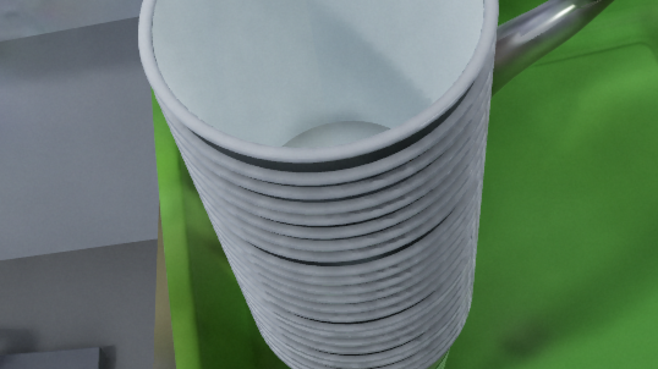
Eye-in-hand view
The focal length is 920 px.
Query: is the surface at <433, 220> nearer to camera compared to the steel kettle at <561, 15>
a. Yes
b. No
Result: a
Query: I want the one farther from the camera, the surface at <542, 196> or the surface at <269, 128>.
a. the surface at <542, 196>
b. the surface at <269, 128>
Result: a
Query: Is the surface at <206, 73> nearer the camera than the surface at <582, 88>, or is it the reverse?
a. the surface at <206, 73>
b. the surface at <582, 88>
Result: a
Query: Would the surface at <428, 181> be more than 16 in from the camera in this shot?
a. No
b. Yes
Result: a
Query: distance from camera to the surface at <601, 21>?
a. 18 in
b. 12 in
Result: a
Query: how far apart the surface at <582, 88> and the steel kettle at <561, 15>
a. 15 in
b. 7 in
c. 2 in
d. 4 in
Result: d
